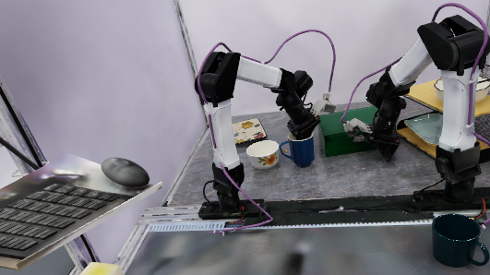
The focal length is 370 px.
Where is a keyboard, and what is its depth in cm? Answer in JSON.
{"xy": [19, 238], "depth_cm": 56.2}
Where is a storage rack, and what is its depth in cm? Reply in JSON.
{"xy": [481, 108], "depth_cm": 101.8}
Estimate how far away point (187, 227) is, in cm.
112.1
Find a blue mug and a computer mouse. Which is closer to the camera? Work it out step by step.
Blue mug: pixel (306, 154), depth ≈ 122.7 cm
Computer mouse: pixel (113, 167), depth ≈ 69.8 cm
Comparison: 69.8 < 122.7
Closer: computer mouse
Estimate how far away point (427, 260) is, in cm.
82.5
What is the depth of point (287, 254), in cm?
93.4
